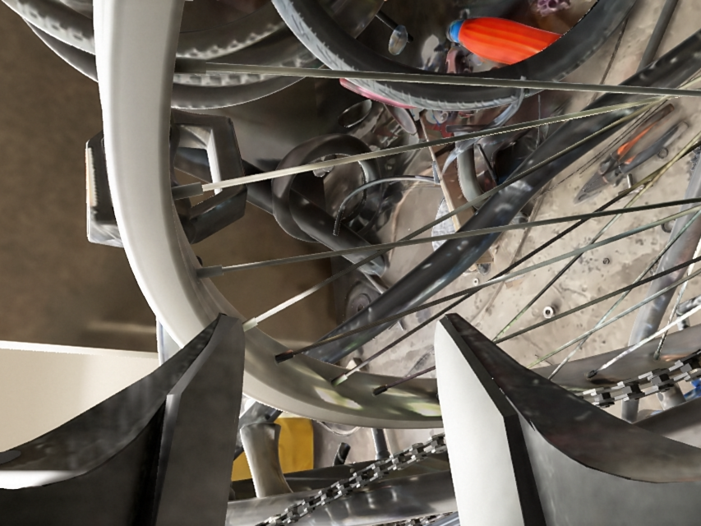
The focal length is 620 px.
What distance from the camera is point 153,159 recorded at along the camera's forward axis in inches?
5.91

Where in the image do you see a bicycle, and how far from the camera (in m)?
(147,124), 0.141 m

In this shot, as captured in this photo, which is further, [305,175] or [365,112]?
[305,175]

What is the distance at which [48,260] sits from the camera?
47.49 inches

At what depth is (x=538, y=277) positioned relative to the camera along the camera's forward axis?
1.109m

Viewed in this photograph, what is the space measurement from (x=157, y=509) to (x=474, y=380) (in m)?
0.054

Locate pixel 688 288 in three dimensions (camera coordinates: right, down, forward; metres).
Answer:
(0.481, 0.036, 0.900)

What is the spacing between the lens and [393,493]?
0.330 m

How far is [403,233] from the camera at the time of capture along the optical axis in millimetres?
1426

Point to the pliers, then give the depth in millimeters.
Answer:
(614, 172), 1009 millimeters

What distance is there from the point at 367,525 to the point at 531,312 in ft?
2.728

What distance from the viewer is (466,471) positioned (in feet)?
0.391

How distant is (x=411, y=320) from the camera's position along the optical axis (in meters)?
1.359

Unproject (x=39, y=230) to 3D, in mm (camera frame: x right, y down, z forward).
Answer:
(-614, -64, 1217)

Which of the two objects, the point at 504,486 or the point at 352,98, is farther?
the point at 352,98

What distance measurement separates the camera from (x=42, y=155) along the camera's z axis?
1276 millimetres

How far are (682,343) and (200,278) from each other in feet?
1.324

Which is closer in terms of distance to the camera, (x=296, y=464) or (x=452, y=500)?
(x=452, y=500)

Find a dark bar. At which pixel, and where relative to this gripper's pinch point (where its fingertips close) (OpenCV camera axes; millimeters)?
(656, 43), offset (481, -353, 841)

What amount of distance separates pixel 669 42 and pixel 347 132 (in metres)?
0.866
